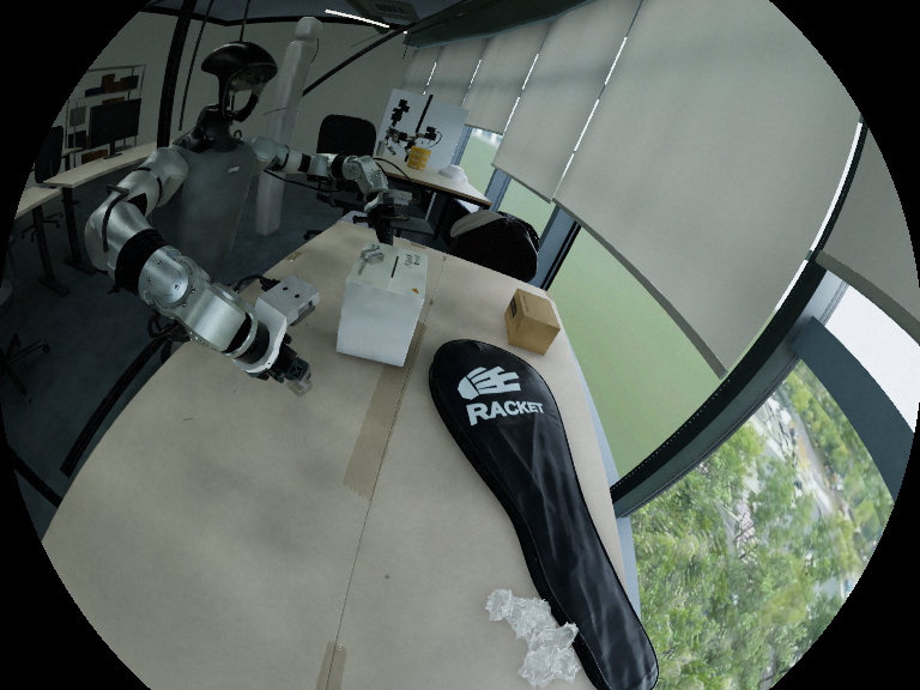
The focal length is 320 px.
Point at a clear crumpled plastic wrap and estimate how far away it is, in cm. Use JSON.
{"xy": [552, 649], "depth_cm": 22.6}
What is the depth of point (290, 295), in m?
0.315
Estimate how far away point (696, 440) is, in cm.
52.6
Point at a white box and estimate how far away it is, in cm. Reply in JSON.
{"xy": [375, 295], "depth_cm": 45.8}
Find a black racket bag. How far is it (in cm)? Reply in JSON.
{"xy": [533, 464], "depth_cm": 44.0}
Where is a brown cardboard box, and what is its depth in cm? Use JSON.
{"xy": [524, 314], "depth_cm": 67.8}
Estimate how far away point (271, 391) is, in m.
0.411
